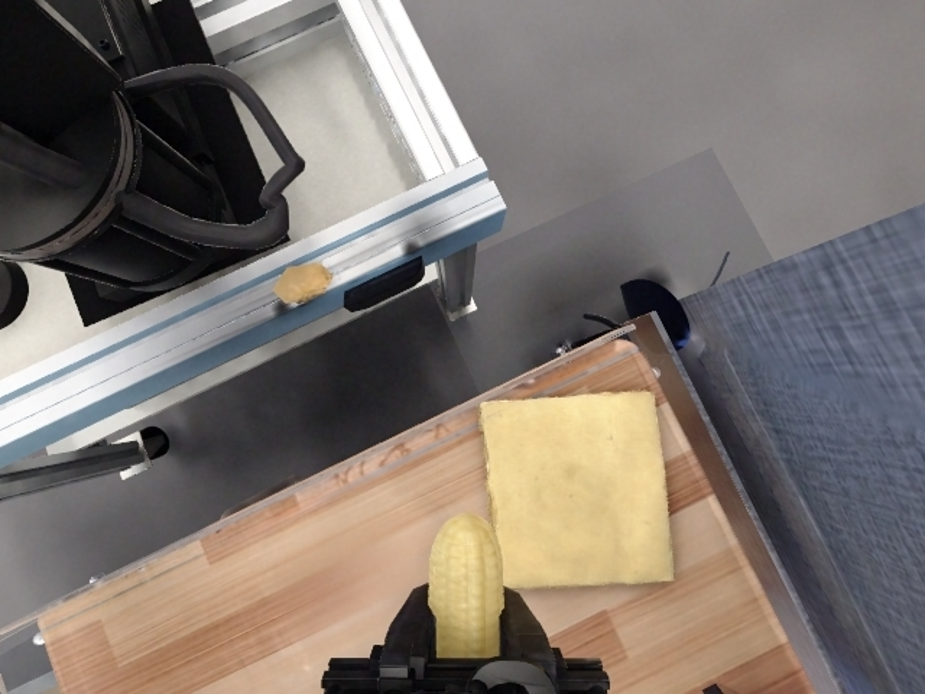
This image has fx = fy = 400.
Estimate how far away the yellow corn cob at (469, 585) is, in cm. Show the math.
True size ≈ 3.1 cm
Endpoints: (429, 585), (502, 585)
Size in pixels = 502 - 429 = 73 px
Distance from the camera = focal length · true size / size in pixels = 400 · 3.1 / 73 = 17.0 cm
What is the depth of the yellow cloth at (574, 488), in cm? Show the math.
True size ≈ 11.0 cm
Endpoints: (566, 394), (584, 585)
Size in pixels = √((584 - 566)² + (585 - 394)²) = 192 px
Distance from the camera = focal length · true size / size in pixels = 400 · 11.0 / 192 = 22.9 cm
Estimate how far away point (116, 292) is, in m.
0.241
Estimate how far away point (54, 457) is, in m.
0.542
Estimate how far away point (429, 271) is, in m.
0.603
